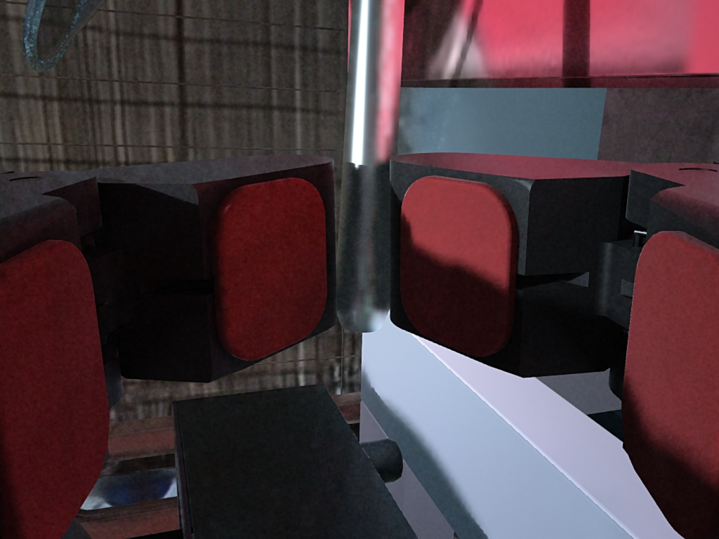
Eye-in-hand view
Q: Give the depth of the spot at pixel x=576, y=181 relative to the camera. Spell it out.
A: one hundred fourteen millimetres
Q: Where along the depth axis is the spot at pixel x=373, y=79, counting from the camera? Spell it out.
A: one hundred fifty-three millimetres
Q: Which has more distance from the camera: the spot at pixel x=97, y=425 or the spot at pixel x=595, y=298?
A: the spot at pixel x=595, y=298
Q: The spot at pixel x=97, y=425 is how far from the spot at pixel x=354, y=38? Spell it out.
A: one hundred six millimetres
